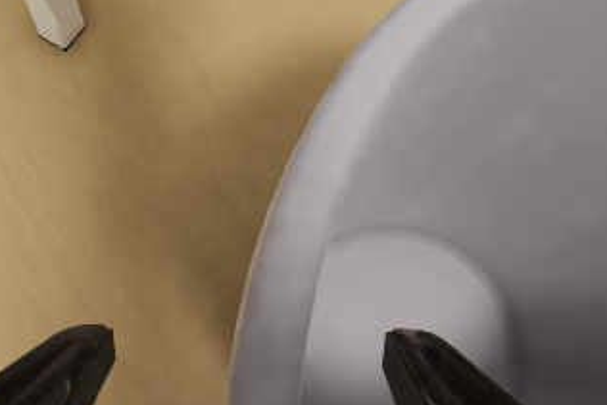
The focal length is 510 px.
[request] How should I move, left or right, to get my gripper in line with point [177, 319]? Tell me briefly.
[reply] Left, as far as I can tell.
[request] sideways offset point [371, 214] vs gripper
In millimetres, please. Tell me briefly.
[reply] Should be 64 mm right.
[request] Along the gripper's forward direction, how far do the fingertips have left to point [371, 214] (millimetres)? Tell me briefly.
[reply] 184 mm in the pointing direction.
